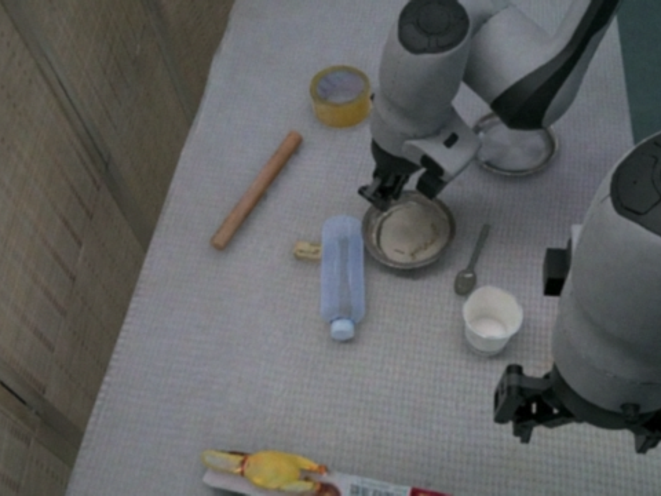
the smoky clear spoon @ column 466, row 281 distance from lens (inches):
40.3
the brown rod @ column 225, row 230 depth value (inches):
42.9
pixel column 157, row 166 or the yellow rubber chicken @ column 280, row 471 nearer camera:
yellow rubber chicken @ column 280, row 471
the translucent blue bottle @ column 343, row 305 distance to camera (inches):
37.9
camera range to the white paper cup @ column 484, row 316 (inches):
38.6
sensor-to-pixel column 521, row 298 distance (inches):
39.5
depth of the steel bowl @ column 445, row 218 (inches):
41.3
